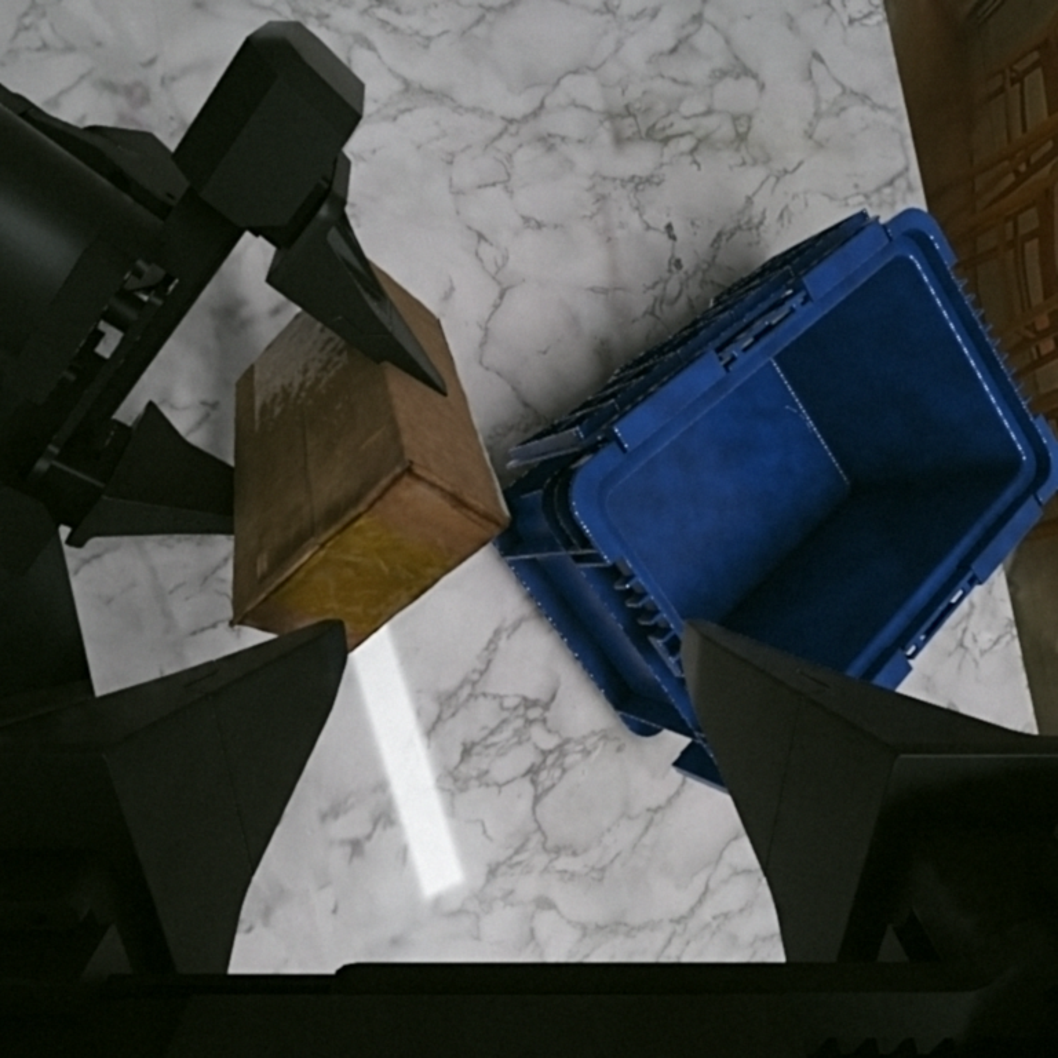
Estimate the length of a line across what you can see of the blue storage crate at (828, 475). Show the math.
Actual span ≈ 32.3 cm
Edge pixels: (577, 659), (996, 352)
Apparent span = √((996 - 577)² + (659 - 352)²) = 519 px
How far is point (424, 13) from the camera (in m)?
0.452
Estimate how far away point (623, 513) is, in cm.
47.0
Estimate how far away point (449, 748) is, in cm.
42.3
